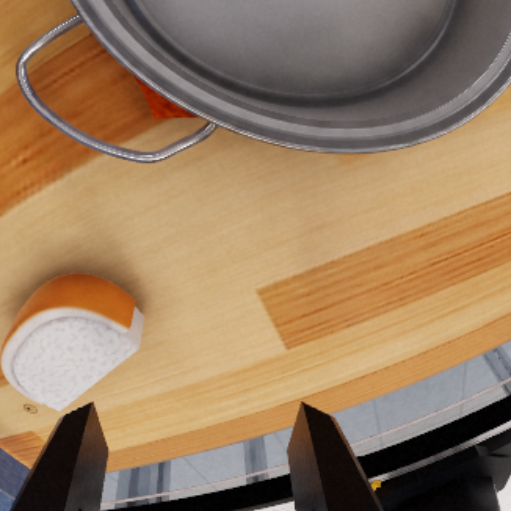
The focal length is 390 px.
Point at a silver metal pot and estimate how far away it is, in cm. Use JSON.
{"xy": [260, 13], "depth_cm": 7.5}
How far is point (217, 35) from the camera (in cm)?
7.9
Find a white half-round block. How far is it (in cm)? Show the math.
Location: (65, 359)
Endpoints: (33, 293), (101, 379)
Span in pixels = √((101 − 33)² + (379 − 293)²) = 110 px
Physical span ≈ 3.8 cm
Depth = focal length × physical span ÷ span in pixels = 390 × 3.8 ÷ 110 = 13.5 cm
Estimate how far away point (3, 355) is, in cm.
12.5
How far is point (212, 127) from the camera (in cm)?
7.1
